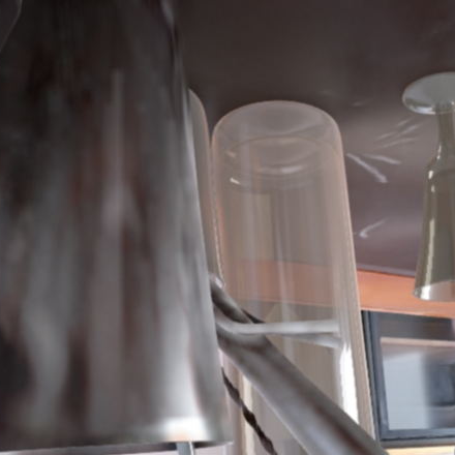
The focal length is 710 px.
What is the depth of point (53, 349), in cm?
18.9
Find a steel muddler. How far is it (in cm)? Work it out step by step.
Pixel: (310, 428)
Opposite edges: (287, 427), (322, 391)
Span in the image = sqrt((322 - 287)**2 + (427 - 391)**2) = 50 px
Real span ~ 2.0 cm
Depth = focal length * real span / span in the image = 710 * 2.0 / 50 = 28.4 cm
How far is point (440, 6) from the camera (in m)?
0.295
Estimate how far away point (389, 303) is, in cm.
84.1
